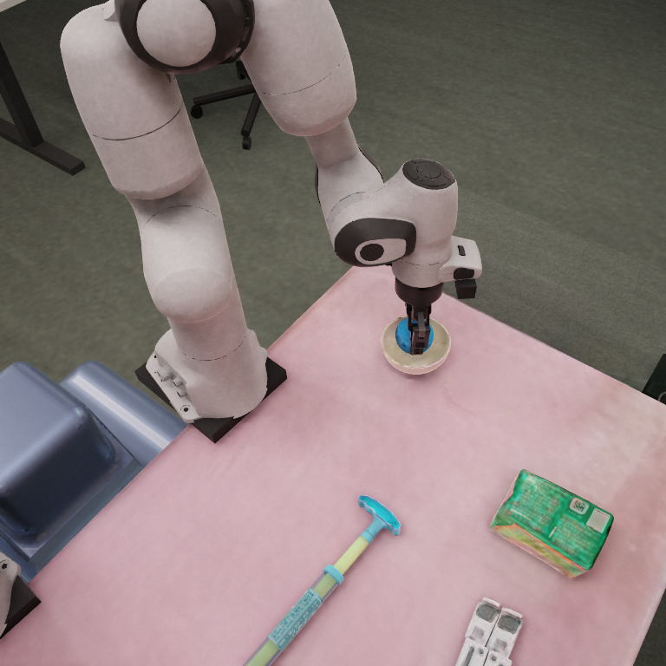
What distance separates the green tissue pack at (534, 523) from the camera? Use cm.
92.8 centimeters
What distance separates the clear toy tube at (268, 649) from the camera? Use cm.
86.1 centimeters
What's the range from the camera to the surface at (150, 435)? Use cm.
152.7 centimeters
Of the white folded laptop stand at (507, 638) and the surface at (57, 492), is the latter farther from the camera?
Yes
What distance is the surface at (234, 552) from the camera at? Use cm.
97.8 centimeters
